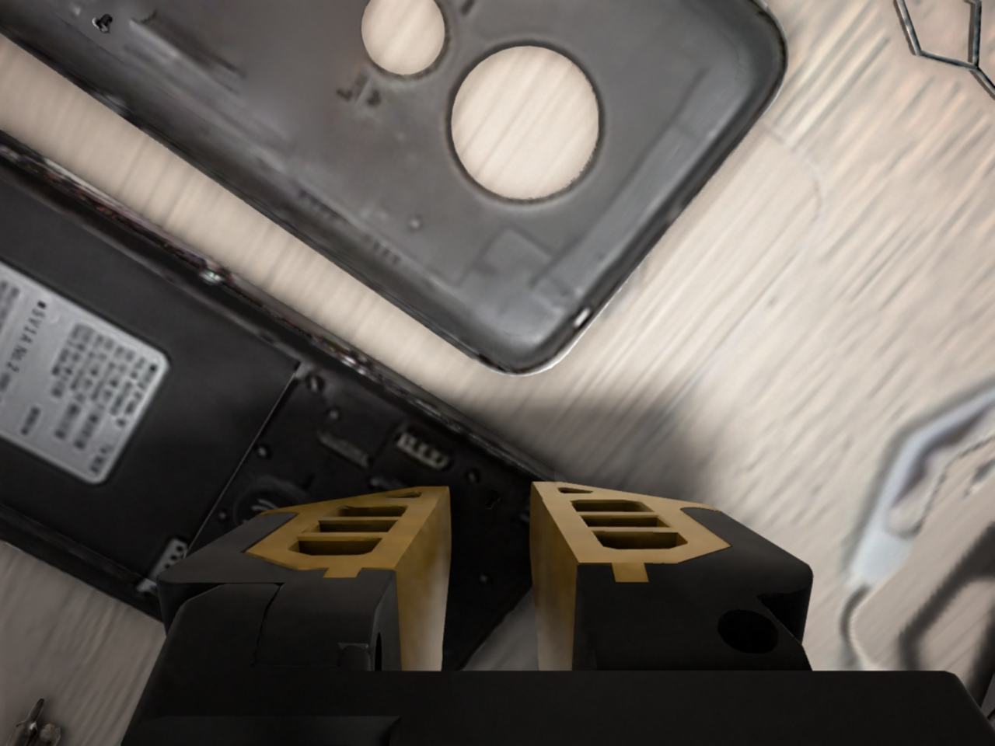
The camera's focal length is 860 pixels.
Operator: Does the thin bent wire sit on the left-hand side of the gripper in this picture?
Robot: No.
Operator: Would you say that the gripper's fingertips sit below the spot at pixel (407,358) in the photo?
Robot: Yes.
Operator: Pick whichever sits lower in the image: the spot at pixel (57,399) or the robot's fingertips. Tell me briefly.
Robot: The robot's fingertips are lower in the image.
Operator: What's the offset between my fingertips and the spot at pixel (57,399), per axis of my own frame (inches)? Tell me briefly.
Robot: Shift 3.2 inches left, 0.8 inches up and 0.4 inches forward.
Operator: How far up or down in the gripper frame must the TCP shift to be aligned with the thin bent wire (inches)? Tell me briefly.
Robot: Estimate: 3.2 inches up.
